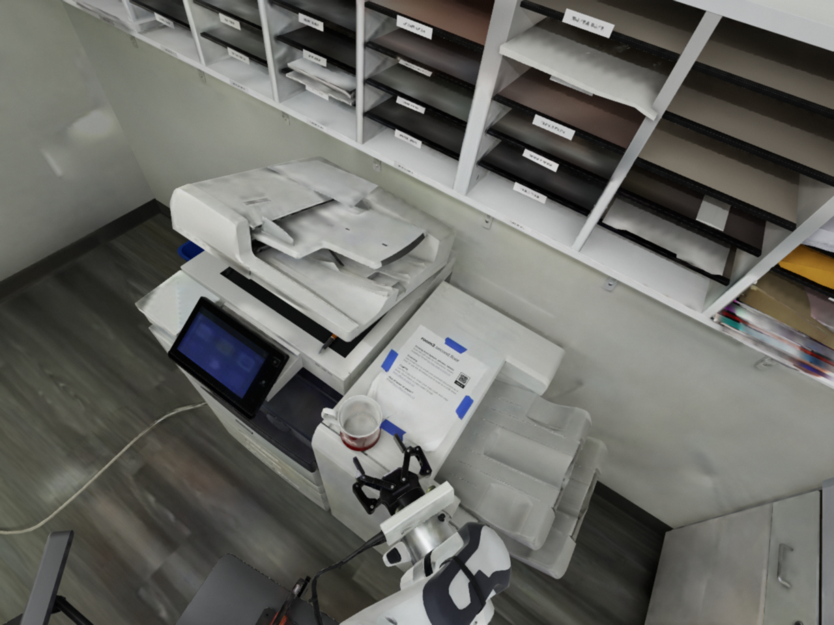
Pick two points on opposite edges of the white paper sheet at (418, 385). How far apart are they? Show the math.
True span ≈ 23.7 cm
Edges: (382, 363), (465, 414)
Apparent span = √((465 − 382)² + (414 − 363)²) = 97 px
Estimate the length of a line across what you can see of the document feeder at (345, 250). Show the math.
True span ≈ 53.9 cm
Edges: (228, 175), (410, 292)
Apparent span = √((410 − 228)² + (292 − 175)²) = 216 px
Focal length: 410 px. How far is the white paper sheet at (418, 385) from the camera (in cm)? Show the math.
Distance from the camera = focal length × true span ÷ apparent span = 410 × 23.7 ÷ 97 = 100.2 cm
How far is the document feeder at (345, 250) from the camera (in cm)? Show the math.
Distance from the camera = focal length × true span ÷ apparent span = 410 × 53.9 ÷ 216 = 102.3 cm
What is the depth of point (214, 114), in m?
1.660
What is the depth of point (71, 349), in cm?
202.1
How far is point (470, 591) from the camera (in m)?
0.492
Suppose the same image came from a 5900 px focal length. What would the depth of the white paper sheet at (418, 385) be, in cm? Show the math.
Distance from the camera = focal length × true span ÷ apparent span = 5900 × 23.7 ÷ 97 = 1441.5 cm
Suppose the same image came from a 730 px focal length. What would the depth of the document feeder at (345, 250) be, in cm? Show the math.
Distance from the camera = focal length × true span ÷ apparent span = 730 × 53.9 ÷ 216 = 182.2 cm
